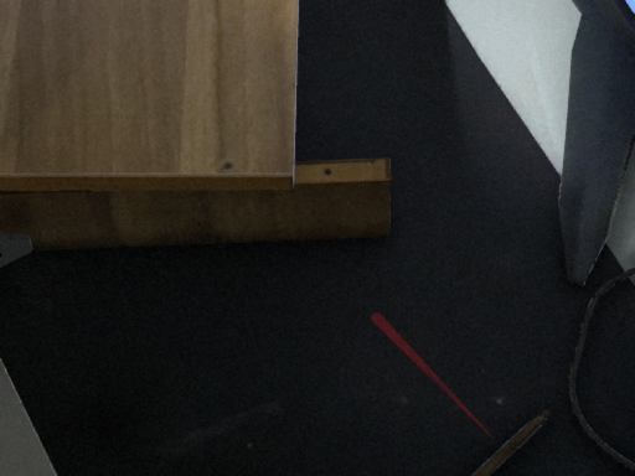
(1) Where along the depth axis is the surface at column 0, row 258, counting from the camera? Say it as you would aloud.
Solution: Thirty-nine inches
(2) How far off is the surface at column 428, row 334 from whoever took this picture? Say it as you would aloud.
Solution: Forty inches
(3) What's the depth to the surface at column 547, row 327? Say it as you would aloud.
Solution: Forty inches
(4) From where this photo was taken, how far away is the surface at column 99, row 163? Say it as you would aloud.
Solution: Thirty-seven inches
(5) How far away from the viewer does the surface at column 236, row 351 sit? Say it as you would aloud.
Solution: Forty inches
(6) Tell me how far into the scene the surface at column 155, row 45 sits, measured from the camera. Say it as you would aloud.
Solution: Thirty-eight inches
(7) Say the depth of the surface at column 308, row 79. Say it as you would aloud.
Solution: Forty-three inches
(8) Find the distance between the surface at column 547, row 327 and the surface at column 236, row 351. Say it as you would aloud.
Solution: Six inches
